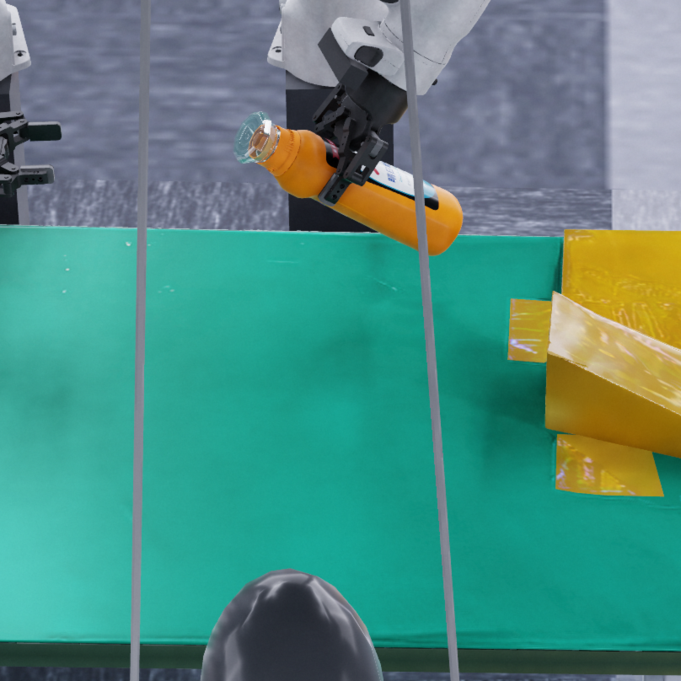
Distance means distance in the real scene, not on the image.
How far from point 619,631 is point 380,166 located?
2.181ft

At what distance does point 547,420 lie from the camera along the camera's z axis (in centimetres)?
432.0

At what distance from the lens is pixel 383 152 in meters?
4.28

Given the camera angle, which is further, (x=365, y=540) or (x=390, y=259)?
(x=390, y=259)

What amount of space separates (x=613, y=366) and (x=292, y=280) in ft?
1.61

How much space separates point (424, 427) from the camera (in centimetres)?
433.4

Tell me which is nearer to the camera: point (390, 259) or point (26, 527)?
point (26, 527)

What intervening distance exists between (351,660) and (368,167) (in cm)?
176.9

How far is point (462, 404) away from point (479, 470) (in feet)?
0.42

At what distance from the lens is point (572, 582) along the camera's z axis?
4102 millimetres

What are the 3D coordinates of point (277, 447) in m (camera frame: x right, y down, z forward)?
(-0.072, 0.123, 4.307)

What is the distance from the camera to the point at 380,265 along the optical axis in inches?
181.24

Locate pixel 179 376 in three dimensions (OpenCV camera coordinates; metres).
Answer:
(-0.189, 0.042, 4.423)

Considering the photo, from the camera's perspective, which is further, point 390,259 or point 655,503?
point 390,259

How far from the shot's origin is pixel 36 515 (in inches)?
165.81

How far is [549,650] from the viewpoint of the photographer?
4.01 m

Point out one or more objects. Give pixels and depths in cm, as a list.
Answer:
- yellow block [659, 346]: 433.5 cm

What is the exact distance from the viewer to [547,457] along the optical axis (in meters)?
4.29
